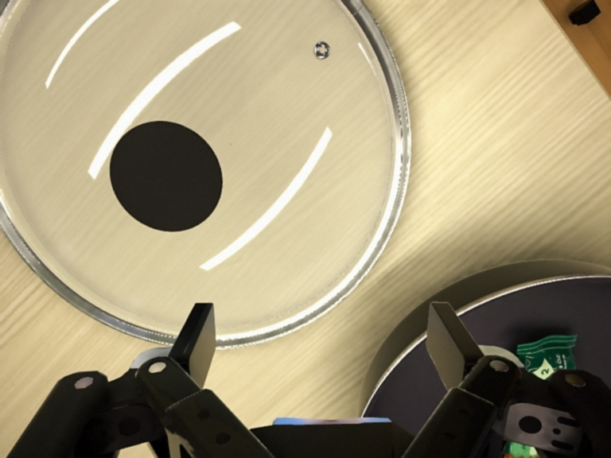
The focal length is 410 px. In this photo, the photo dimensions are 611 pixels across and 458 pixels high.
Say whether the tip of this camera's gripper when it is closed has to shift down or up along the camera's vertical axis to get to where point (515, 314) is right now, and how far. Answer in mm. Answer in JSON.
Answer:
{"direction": "down", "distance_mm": 30}

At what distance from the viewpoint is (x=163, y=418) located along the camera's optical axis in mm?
101

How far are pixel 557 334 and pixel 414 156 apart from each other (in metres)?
0.181

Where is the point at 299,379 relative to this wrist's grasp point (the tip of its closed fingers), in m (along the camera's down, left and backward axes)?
(0.088, 0.011, -0.152)

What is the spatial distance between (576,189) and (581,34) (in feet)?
2.781

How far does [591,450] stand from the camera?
11.4cm

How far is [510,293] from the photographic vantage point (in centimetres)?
23.7

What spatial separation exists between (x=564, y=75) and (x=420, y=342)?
0.622ft

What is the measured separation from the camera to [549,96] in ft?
0.852

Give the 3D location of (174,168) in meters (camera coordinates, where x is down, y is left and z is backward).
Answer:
(-0.030, 0.066, -0.207)

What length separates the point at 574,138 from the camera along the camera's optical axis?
0.879 feet

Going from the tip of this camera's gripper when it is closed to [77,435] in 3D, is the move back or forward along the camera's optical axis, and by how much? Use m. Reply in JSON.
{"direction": "back", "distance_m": 0.078}

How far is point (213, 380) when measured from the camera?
1.079 ft

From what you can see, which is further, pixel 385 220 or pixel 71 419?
pixel 385 220

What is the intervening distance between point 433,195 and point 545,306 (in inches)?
4.90

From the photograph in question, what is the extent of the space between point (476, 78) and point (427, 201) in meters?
0.083

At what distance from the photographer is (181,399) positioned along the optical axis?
0.105 meters

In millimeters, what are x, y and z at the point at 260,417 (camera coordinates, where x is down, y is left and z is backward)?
(158, 38, -341)

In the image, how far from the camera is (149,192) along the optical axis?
0.691 ft

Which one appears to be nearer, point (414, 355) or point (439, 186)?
point (439, 186)

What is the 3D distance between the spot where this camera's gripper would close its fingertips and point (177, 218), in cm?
9.3

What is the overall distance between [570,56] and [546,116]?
3.7 cm

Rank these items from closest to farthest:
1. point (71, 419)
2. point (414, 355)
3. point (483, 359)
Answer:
point (71, 419), point (483, 359), point (414, 355)

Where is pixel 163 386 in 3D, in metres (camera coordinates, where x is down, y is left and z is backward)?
(0.042, 0.038, -0.110)

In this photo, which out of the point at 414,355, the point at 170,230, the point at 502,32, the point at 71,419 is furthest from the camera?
the point at 414,355

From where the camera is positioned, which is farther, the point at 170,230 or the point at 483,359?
the point at 170,230

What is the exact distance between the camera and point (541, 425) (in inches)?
4.45
